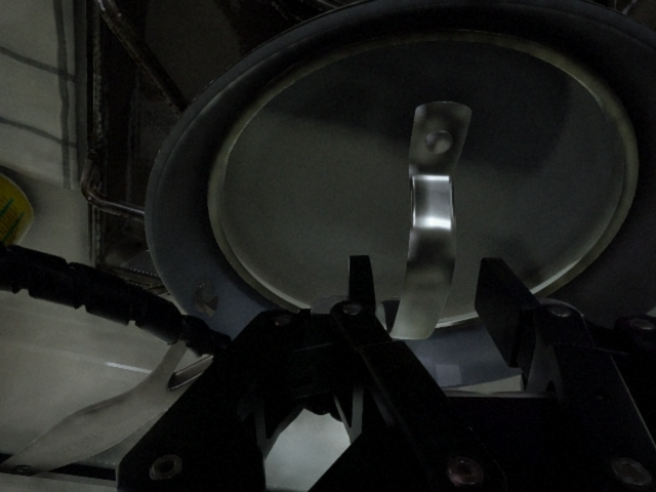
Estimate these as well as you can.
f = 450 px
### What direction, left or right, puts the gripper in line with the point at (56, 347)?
left

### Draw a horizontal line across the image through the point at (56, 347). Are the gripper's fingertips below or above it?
above

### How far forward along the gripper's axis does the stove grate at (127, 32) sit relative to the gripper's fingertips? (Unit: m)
0.020

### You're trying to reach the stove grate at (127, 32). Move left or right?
left

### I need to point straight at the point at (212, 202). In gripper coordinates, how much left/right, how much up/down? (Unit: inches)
3.2 left; 0.9 up

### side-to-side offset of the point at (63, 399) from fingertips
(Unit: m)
0.227 left

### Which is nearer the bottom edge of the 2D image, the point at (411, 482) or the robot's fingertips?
the point at (411, 482)

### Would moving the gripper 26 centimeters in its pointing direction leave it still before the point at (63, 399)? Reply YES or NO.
NO

